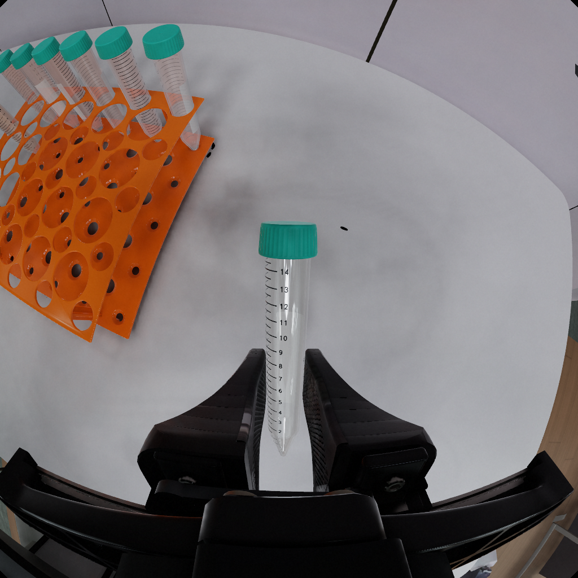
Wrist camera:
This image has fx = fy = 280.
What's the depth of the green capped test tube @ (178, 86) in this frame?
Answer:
12.1 cm
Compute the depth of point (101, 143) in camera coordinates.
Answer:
13.9 cm
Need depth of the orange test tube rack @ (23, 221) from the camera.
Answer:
12.7 cm
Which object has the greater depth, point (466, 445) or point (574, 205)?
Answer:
point (574, 205)
